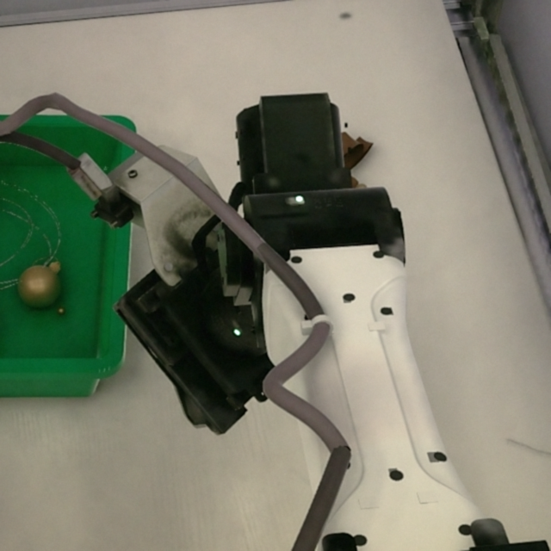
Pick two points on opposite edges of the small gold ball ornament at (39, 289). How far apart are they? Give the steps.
Real span ≈ 3.3 cm
Endpoints: (38, 265), (40, 307)
Span in pixels = √((40 - 38)² + (307 - 265)²) = 42 px
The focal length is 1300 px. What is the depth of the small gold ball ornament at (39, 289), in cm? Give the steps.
Distance = focal length · real span / span in pixels = 1300 · 3.3 / 42 = 102.1 cm
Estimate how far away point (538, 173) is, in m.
1.16
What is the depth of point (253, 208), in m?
0.60
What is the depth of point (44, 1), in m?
1.23
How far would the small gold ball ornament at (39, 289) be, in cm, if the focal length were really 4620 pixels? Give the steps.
Distance = focal length · real span / span in pixels = 4620 · 3.3 / 42 = 363.0 cm
